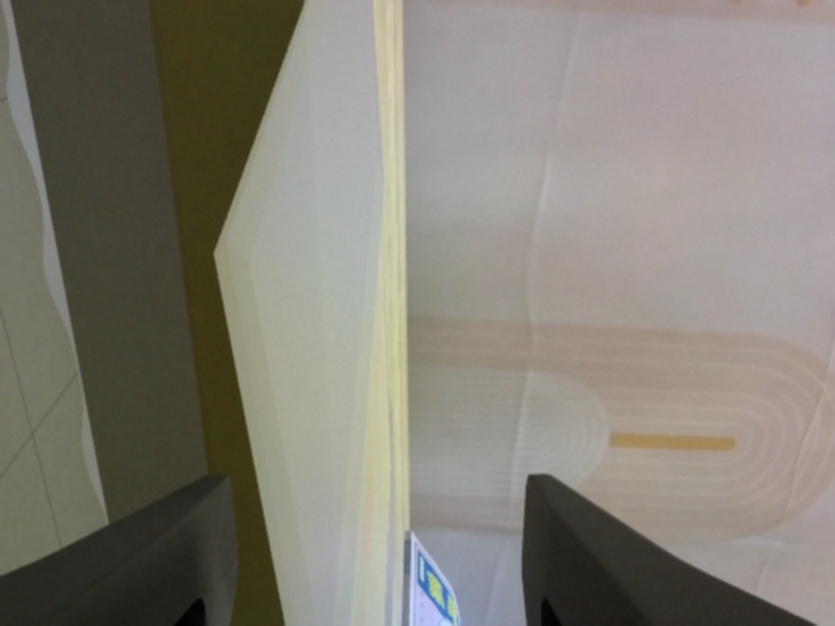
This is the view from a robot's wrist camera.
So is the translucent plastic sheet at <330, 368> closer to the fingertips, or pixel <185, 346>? translucent plastic sheet at <330, 368>
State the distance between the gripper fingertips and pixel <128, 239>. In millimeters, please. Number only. 114
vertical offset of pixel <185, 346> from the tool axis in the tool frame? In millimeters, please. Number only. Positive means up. -21
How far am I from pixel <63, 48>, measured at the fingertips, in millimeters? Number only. 127
